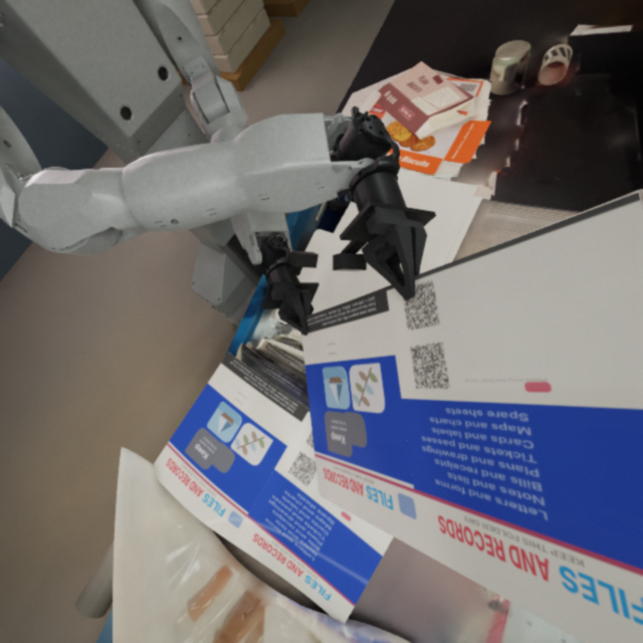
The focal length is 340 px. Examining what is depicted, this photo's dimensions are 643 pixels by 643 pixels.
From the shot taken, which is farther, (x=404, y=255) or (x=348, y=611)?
(x=348, y=611)

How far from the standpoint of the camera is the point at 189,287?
6.876ft

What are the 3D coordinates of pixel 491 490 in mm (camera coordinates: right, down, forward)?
(155, 154, 314)

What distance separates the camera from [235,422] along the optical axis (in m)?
0.733

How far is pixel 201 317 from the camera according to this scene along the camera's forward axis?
1985mm

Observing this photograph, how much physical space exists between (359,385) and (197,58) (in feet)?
2.731

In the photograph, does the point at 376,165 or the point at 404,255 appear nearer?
the point at 404,255

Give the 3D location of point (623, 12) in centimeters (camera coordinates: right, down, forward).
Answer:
(112.3, -114.9, 128.3)

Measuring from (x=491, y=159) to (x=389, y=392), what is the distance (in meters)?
1.120

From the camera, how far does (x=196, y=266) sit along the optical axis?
1.592 m

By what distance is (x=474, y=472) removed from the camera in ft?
1.080

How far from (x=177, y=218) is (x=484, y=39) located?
1643mm

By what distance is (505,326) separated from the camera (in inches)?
11.70

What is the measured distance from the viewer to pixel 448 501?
1.173 ft

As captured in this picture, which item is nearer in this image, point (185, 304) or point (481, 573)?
point (481, 573)

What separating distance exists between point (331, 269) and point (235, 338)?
31.7 centimetres

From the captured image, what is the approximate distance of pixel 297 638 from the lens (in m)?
0.611
